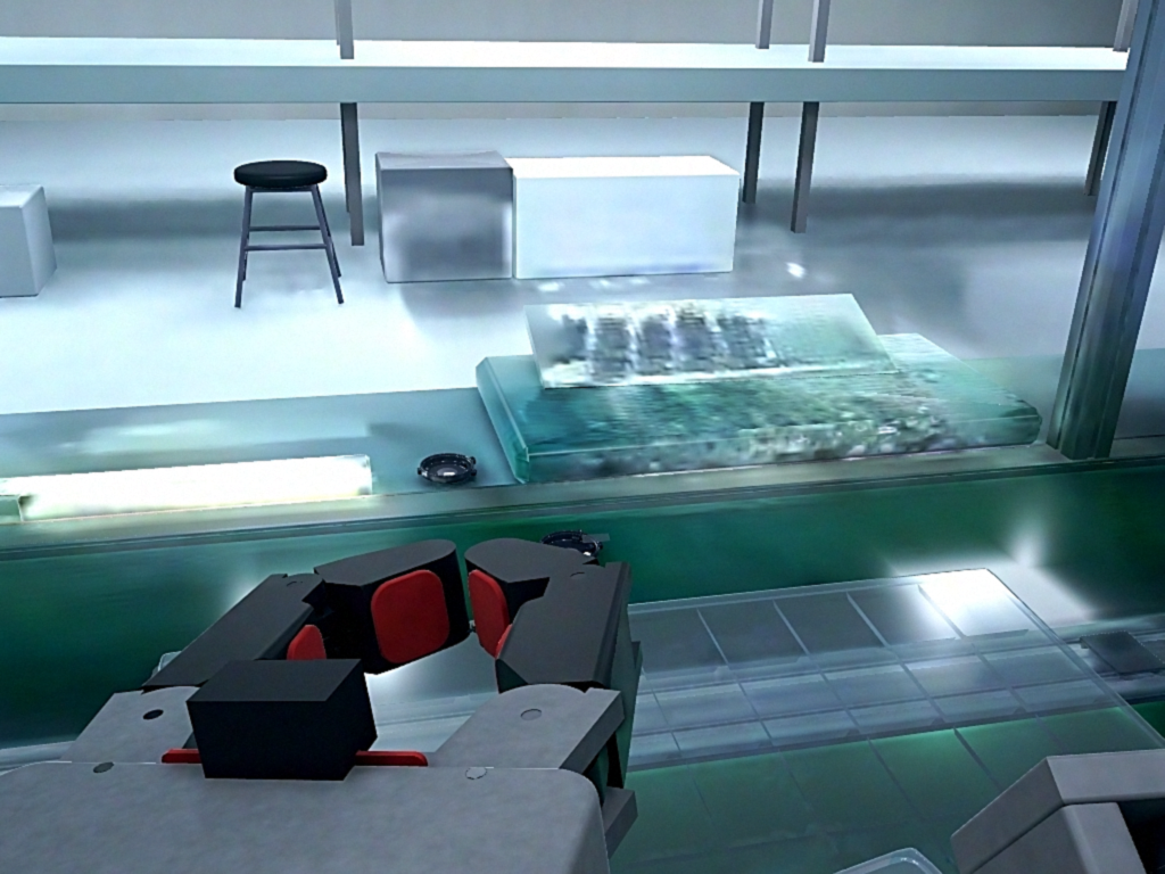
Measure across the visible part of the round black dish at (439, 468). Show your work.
Actual span ≈ 4.7 cm
Endpoints: (417, 468), (474, 468)
Span in the image = 474 - 417 = 57 px
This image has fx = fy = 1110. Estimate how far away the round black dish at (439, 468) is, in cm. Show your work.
Distance from the camera = focal length × actual span / span in the image = 1110 × 4.7 / 57 = 91.5 cm
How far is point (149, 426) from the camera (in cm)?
101.8
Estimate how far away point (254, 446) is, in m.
0.984
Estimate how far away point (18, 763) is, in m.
0.596
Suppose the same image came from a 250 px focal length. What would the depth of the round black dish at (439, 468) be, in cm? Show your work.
Distance from the camera = focal length × actual span / span in the image = 250 × 4.7 / 57 = 20.6 cm
